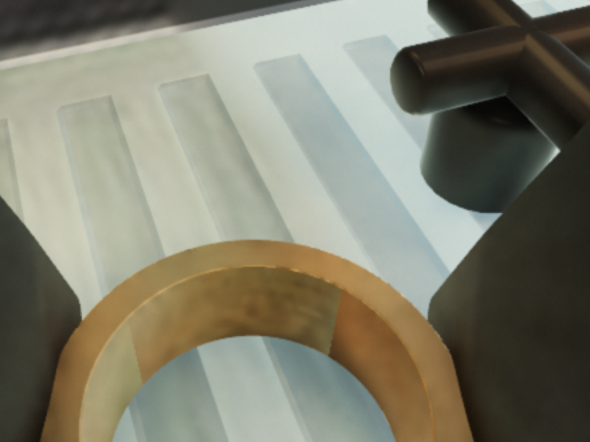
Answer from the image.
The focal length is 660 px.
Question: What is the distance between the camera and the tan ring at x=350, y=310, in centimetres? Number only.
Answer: 7.3

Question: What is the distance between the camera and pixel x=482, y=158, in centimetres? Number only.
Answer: 9.2

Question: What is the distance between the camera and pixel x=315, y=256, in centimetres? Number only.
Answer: 7.4

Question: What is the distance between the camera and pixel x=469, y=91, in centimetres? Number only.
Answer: 8.3

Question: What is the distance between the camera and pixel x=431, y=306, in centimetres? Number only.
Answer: 7.4

